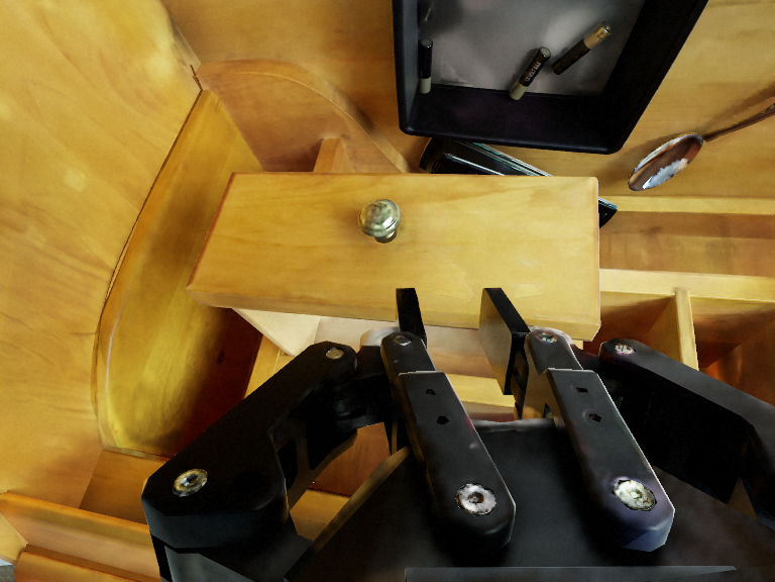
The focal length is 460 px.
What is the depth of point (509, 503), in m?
0.070
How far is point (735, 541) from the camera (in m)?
0.073
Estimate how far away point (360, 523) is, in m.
0.074
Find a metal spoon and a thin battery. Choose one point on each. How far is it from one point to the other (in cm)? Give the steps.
Metal spoon: pixel (678, 147), depth ≈ 39.6 cm
Thin battery: pixel (423, 81), depth ≈ 36.6 cm
Offset across the image ≈ 22.4 cm
Depth offset = 39.6 − 36.6 = 3.0 cm
Straight-line distance = √(offset across the image² + depth offset²) = √(22.4² + 3.0²) = 22.6 cm
